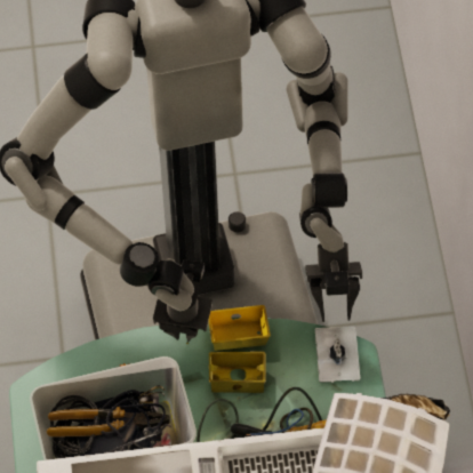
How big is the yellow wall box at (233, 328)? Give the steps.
True size ≈ 11.7 cm
Edges: (210, 331), (268, 324)
Size in the image = √((268 − 210)² + (331 − 324)²) = 58 px
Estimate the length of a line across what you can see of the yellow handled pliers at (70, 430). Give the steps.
True size ≈ 11.7 cm
Edges: (47, 432), (111, 429)
Size in the image = √((111 − 47)² + (432 − 429)²) = 64 px
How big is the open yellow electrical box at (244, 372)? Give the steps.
True size ≈ 10.9 cm
Edges: (209, 372), (266, 372)
Size in the image = 266 − 209 = 57 px
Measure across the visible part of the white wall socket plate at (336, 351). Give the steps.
True size ≈ 7.6 cm
Edges: (317, 356), (357, 352)
Size in the image = √((357 − 317)² + (356 − 352)²) = 40 px
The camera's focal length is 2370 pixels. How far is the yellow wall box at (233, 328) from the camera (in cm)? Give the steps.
Depth = focal length × true size / size in the image = 2370 × 11.7 / 58 = 478.1 cm
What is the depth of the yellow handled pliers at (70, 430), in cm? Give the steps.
Depth = focal length × true size / size in the image = 2370 × 11.7 / 64 = 433.3 cm
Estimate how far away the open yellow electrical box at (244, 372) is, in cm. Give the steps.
Depth = focal length × true size / size in the image = 2370 × 10.9 / 57 = 453.2 cm
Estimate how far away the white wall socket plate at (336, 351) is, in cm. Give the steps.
Depth = focal length × true size / size in the image = 2370 × 7.6 / 40 = 450.3 cm
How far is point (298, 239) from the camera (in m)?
5.55
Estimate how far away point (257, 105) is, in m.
5.77
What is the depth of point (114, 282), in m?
5.27
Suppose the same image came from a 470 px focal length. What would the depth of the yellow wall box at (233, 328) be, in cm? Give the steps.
Depth = focal length × true size / size in the image = 470 × 11.7 / 58 = 94.8 cm
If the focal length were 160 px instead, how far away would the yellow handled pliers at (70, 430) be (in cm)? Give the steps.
Depth = focal length × true size / size in the image = 160 × 11.7 / 64 = 29.2 cm
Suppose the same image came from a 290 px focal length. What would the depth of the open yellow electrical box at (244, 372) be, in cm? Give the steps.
Depth = focal length × true size / size in the image = 290 × 10.9 / 57 = 55.5 cm
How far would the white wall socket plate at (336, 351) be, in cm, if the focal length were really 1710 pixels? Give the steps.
Depth = focal length × true size / size in the image = 1710 × 7.6 / 40 = 324.9 cm
